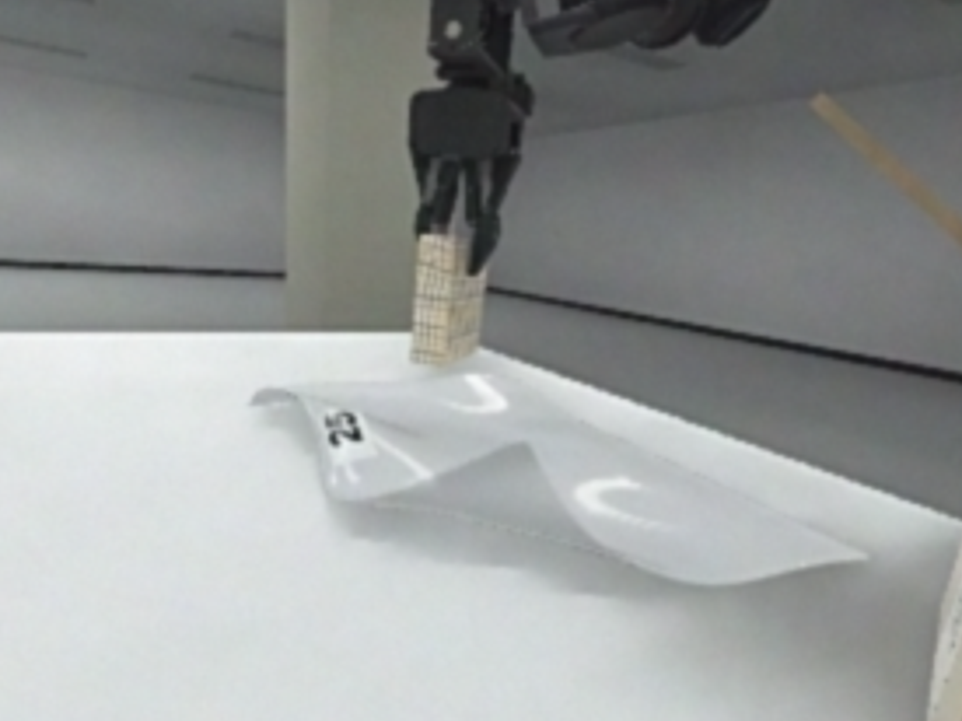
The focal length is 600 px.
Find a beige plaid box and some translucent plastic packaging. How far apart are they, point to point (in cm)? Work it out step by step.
Beige plaid box: pixel (446, 334), depth ≈ 48.2 cm
Translucent plastic packaging: pixel (655, 502), depth ≈ 28.0 cm
Gap across the image ≈ 14.5 cm
Depth gap = 48.2 − 28.0 = 20.2 cm
Total distance = √(gap across the image² + depth gap²) = √(14.5² + 20.2²) = 24.9 cm
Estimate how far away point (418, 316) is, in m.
0.49
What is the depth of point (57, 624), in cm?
17.2
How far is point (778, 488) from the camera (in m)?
0.33
